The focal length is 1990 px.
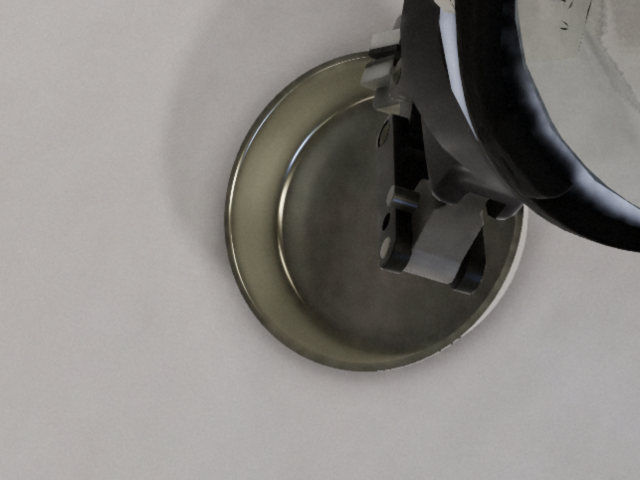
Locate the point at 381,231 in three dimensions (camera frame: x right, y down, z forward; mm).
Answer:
(16, -2, 507)

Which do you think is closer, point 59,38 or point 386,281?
point 386,281

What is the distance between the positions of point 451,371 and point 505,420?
2.2 centimetres

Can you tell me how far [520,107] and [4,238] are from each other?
303 millimetres

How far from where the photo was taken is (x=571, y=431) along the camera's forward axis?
0.595 meters

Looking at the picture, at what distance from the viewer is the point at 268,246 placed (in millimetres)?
613

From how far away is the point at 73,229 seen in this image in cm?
63.4

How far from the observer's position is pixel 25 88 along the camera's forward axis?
644mm

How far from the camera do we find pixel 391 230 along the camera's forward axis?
0.499m

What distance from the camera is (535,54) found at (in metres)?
0.354

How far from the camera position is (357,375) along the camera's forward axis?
2.001ft

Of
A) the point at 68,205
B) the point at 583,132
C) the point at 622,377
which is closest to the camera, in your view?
the point at 583,132

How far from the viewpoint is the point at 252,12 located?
2.074 ft

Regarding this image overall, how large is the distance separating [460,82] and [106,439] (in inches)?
10.37

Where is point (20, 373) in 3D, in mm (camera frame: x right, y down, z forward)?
(-95, 43, 632)

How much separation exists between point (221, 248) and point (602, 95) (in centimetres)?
29.2

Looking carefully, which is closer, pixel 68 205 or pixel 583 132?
pixel 583 132

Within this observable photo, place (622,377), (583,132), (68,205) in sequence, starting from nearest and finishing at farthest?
1. (583,132)
2. (622,377)
3. (68,205)

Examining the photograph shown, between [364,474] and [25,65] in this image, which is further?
[25,65]

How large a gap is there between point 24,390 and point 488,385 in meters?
0.148

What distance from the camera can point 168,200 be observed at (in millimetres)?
629

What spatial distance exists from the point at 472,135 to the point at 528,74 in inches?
2.77

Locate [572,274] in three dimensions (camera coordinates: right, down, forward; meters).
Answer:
(0.076, 0.010, 0.601)
